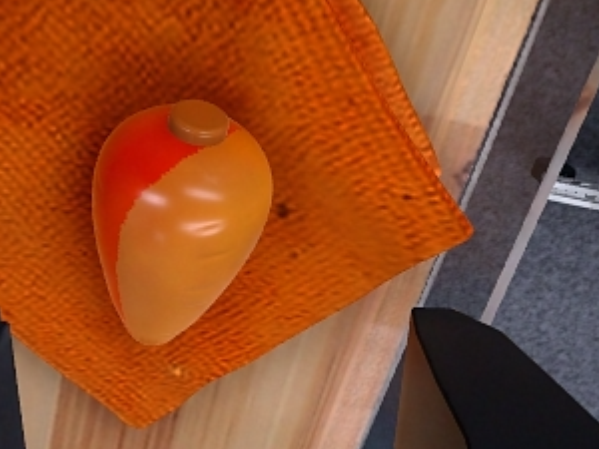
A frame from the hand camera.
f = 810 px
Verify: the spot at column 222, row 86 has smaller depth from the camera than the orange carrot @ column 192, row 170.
No

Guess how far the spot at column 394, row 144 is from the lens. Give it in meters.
That's 0.158 m.

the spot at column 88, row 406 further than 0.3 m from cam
No

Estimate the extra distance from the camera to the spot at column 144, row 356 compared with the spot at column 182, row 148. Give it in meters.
Just about 0.048 m.

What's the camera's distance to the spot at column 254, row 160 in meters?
It's 0.141 m away.

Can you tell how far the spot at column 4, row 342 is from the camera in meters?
Its depth is about 0.099 m.

